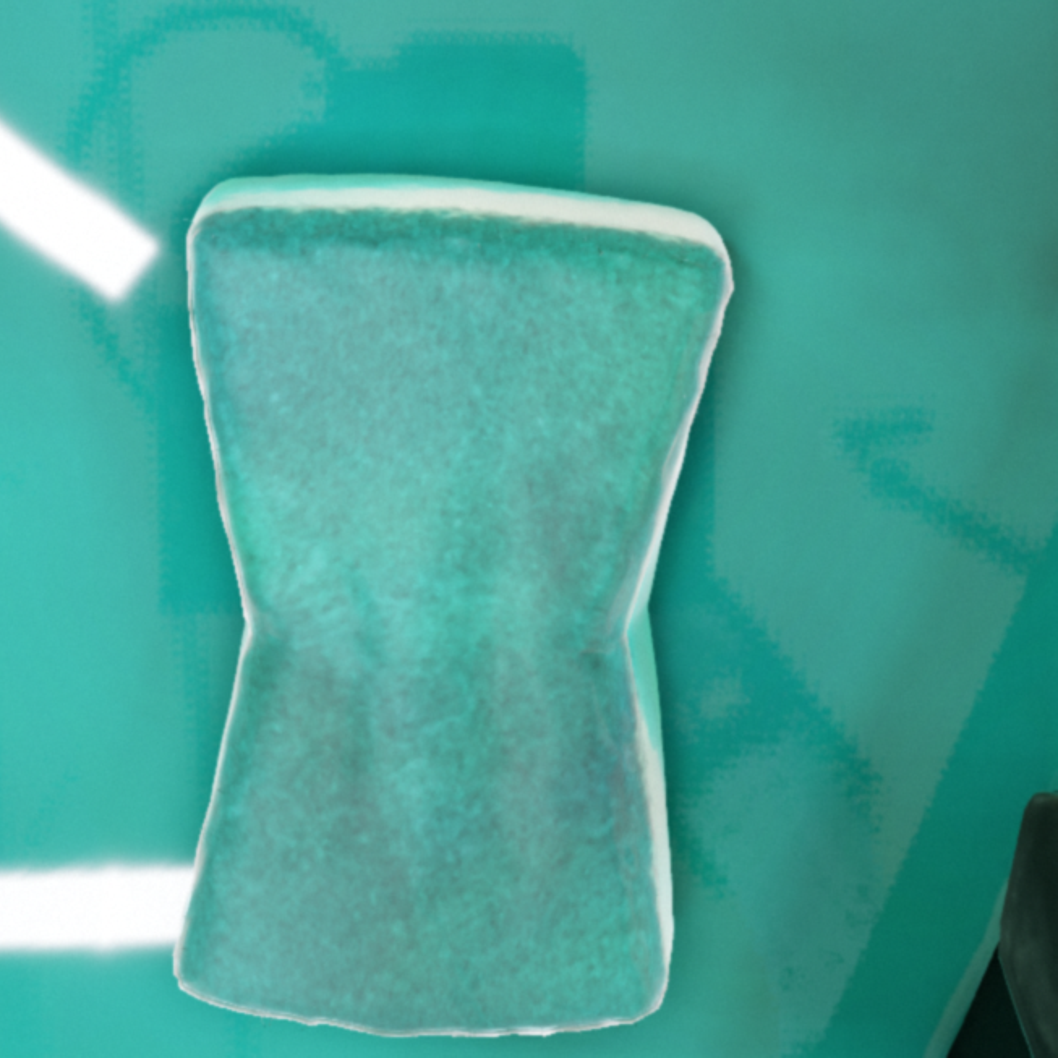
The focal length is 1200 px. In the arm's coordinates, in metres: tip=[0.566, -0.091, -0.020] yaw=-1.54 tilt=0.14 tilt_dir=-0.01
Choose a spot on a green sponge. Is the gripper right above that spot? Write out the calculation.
Green sponge: pixel (494, 678)
Where the gripper would land: (454, 657)
Error right in the image ≈ 0.004 m
Error up in the image ≈ -0.002 m
Image right, in the arm's axes = (cos(yaw), sin(yaw)) = (cos(-1.54), sin(-1.54)) = (0.031, -1.000)
Image up, in the arm's axes = (-sin(yaw), cos(yaw)) = (1.000, 0.031)
Move = error right · image right + error up · image up = 0.004 · (0.031, -1.000) + (-0.002) · (1.000, 0.031) = (-0.002, -0.004) m
New position = tip + move = (0.566, -0.091) + (-0.002, -0.004) = (0.564, -0.095) m
Length of the move = √((-0.002)² + (-0.004)²) = 0.004 m
Lined up (within 0.02 m)? 0.004 < 0.02, so yes
